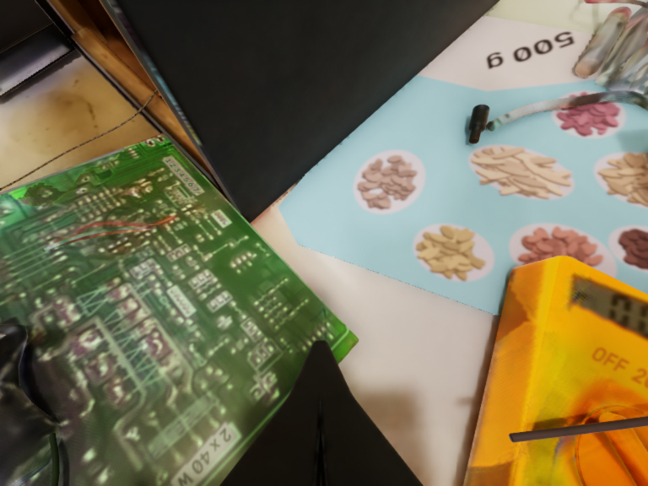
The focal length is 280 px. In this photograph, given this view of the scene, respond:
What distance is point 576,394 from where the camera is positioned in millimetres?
100

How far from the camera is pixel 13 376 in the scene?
0.281ft

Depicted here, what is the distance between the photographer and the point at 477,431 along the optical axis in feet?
0.384

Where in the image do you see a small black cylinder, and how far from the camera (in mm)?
[483, 113], 162 mm

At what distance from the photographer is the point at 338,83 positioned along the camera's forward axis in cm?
12.4

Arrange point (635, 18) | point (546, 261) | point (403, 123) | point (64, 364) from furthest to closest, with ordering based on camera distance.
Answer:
1. point (635, 18)
2. point (403, 123)
3. point (546, 261)
4. point (64, 364)

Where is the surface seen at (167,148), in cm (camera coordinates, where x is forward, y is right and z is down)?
(15.0, -8.5, -5.2)

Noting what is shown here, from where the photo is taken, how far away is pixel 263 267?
0.126 metres

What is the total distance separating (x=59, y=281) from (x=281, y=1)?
12.7 centimetres

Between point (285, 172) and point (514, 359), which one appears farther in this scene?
point (285, 172)

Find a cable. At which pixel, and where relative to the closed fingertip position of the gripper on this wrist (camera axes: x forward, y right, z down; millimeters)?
[583,99], offset (72, 165, -131)

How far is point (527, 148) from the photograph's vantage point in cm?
16.8

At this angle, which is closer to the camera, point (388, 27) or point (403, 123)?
point (388, 27)

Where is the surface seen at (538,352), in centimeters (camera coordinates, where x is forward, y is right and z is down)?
(10.5, 8.2, 4.2)

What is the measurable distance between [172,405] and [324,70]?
137 millimetres

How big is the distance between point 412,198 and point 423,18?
3.61 inches

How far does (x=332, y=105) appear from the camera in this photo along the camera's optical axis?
0.132 meters

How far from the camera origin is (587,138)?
17.1 centimetres

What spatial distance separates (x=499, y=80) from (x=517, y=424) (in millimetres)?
201
